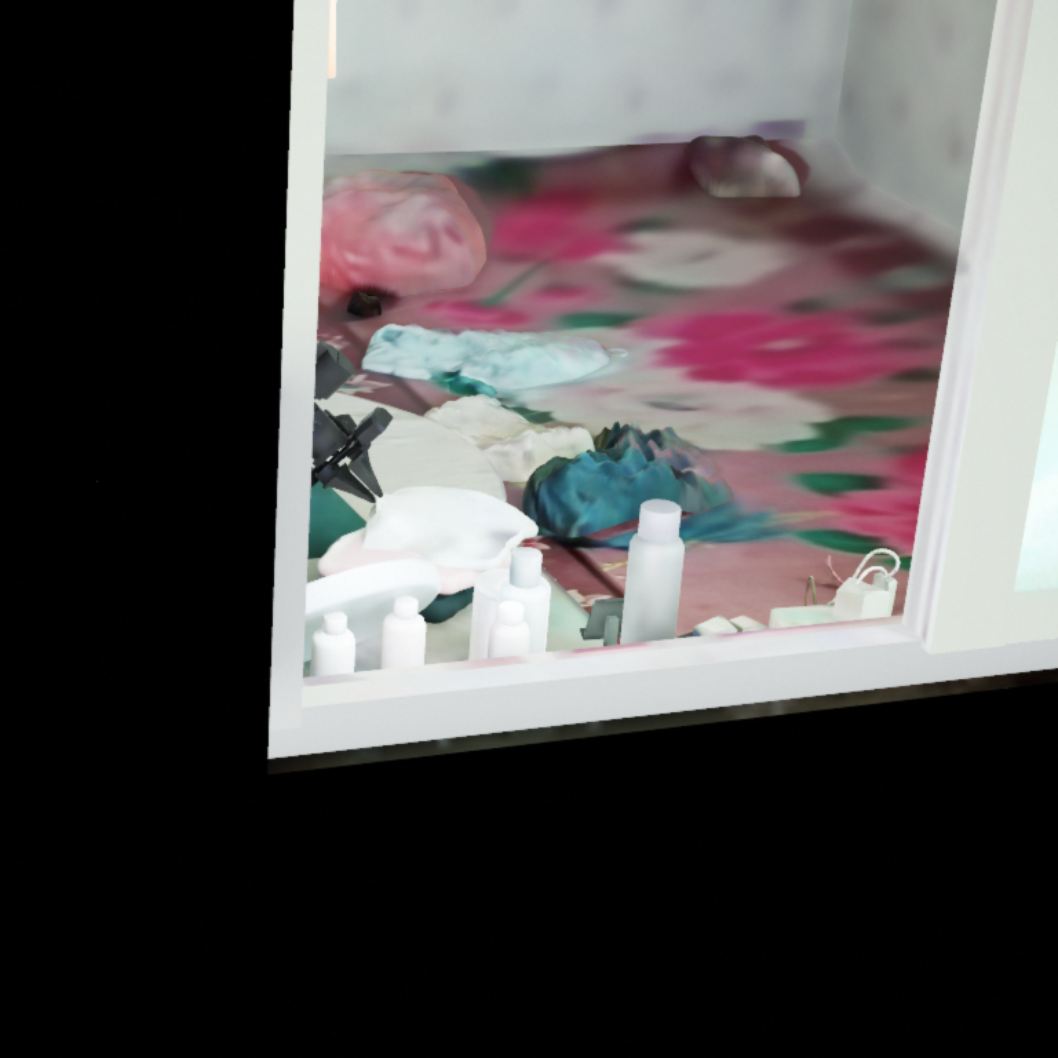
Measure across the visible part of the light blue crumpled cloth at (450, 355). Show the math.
True span ≈ 46.7 cm
Edge pixels: (366, 350), (604, 365)
Span in pixels = √((604 − 366)² + (365 − 350)²) = 238 px
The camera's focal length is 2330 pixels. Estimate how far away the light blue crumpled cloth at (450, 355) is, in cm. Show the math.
Distance from the camera = focal length × true span / span in pixels = 2330 × 46.7 / 238 = 457.2 cm
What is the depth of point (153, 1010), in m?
2.668
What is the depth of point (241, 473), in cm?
243.3
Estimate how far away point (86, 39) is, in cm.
220.4
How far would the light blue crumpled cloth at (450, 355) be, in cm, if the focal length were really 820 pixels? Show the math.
Distance from the camera = focal length × true span / span in pixels = 820 × 46.7 / 238 = 160.9 cm
